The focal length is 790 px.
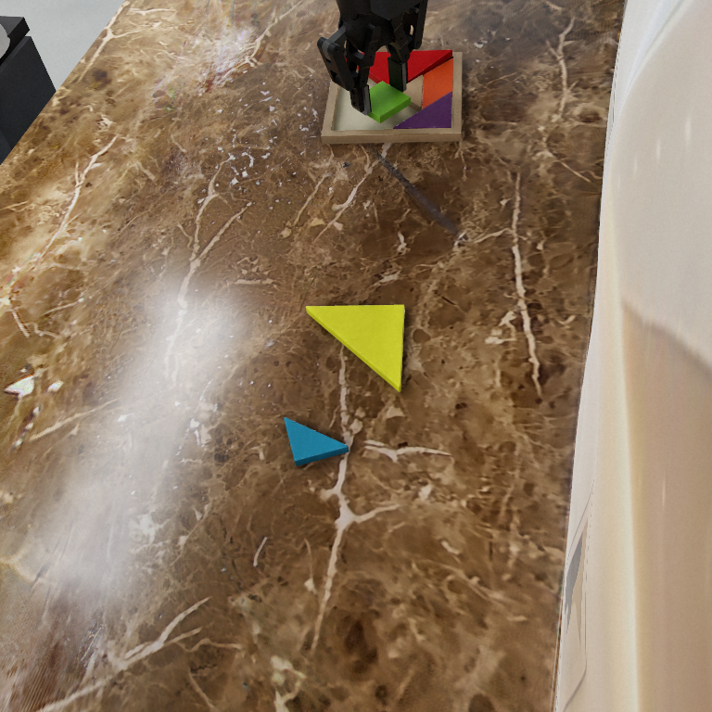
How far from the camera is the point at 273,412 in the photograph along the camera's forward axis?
2.289 ft

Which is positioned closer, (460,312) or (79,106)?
(460,312)

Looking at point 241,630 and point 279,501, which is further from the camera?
point 279,501

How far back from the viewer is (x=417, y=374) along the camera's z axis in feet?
2.320

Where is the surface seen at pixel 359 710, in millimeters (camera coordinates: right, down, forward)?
(2, 245, 544)

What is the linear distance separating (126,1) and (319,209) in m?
0.556

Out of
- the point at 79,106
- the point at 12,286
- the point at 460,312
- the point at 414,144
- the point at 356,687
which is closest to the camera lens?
the point at 356,687

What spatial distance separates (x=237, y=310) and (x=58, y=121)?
16.42 inches

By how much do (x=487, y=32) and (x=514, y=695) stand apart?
0.806 m

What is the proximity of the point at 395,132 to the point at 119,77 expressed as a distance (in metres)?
0.398

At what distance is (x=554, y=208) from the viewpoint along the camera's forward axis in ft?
2.673

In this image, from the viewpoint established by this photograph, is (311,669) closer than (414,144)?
Yes

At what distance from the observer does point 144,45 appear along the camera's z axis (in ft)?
3.523

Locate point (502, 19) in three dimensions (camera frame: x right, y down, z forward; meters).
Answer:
(0.191, -0.440, 1.030)

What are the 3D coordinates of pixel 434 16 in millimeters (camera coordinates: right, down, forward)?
(104, -452, 1049)

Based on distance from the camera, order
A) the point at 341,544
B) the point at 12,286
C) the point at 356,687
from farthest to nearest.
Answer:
the point at 12,286 > the point at 341,544 > the point at 356,687

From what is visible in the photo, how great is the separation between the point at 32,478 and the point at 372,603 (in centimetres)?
31.6

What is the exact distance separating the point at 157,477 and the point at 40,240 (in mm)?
347

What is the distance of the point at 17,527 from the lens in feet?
2.146

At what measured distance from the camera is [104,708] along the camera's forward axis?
561mm

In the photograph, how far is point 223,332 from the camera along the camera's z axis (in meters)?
0.758

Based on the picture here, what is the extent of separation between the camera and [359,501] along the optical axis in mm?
638

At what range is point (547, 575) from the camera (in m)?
0.587
